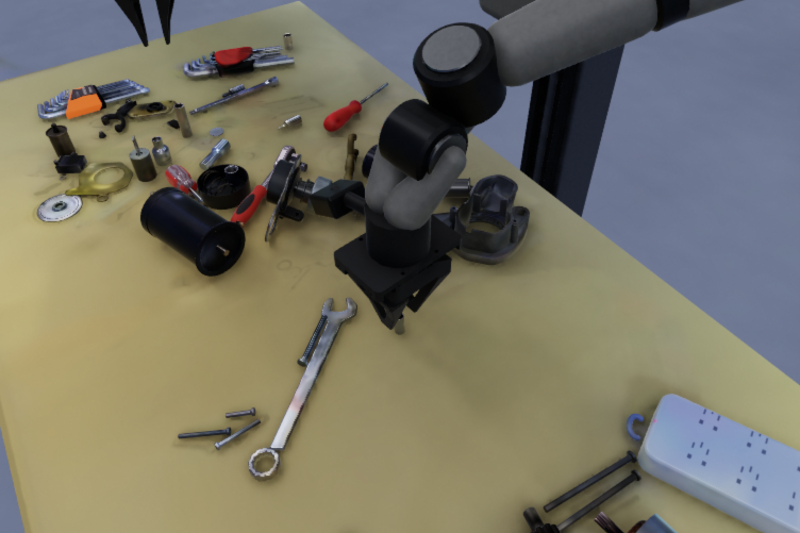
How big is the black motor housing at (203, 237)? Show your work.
True size ≈ 12.4 cm
Opposite edges: (142, 205), (239, 257)
Size in the image = √((239 - 142)² + (257 - 205)²) = 110 px
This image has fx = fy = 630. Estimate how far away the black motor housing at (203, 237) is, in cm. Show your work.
Depth = focal length · true size / size in the image = 630 · 12.4 / 110 = 71.0 cm
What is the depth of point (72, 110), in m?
0.941
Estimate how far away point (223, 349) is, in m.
0.646
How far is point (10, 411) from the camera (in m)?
0.596
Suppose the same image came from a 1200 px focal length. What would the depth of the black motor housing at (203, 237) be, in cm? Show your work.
Depth = focal length · true size / size in the image = 1200 · 12.4 / 110 = 135.3 cm
